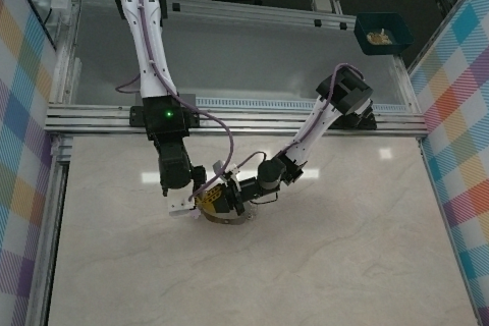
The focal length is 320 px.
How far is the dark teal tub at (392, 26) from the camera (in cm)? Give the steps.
Actual span ~ 23.3 cm
Edge pixels: (354, 34), (411, 34)
Span in pixels = 411 - 354 = 57 px
Depth = focal length * actual span / span in pixels = 320 * 23.3 / 57 = 130.8 cm
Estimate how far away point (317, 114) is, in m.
0.748
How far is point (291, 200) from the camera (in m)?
0.967
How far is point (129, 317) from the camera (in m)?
0.753
